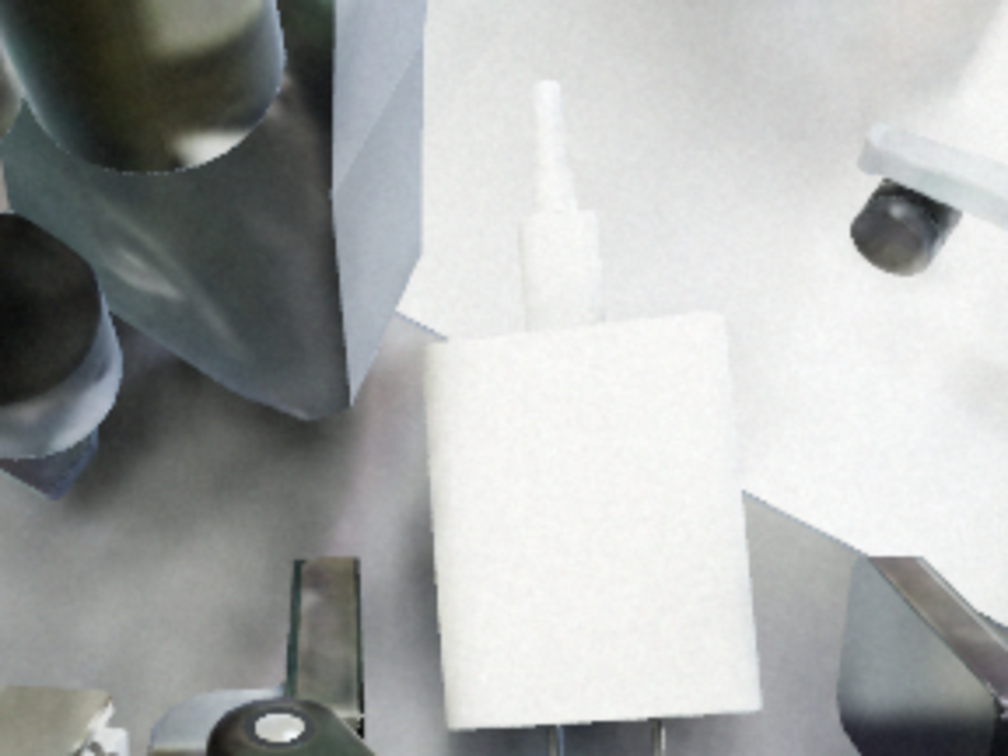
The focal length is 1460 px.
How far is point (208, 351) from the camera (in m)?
0.190
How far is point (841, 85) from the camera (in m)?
1.166
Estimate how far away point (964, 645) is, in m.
0.141
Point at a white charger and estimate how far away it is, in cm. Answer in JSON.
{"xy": [579, 533], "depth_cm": 17.4}
